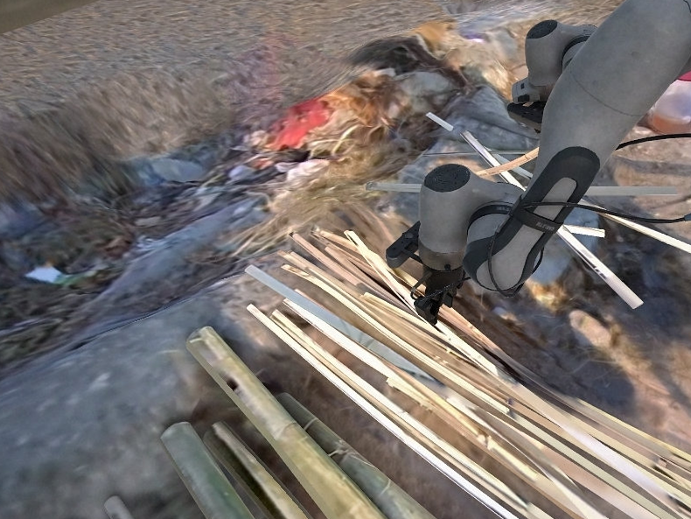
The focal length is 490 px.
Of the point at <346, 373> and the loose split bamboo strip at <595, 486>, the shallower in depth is the loose split bamboo strip at <595, 486>.
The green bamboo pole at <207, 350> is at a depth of 1099 mm.
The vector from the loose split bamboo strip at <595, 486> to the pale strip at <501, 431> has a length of 178 mm.
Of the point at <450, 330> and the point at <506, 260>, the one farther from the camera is the point at <450, 330>.
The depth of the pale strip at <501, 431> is 947 mm.
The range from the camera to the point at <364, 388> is 1085 mm.
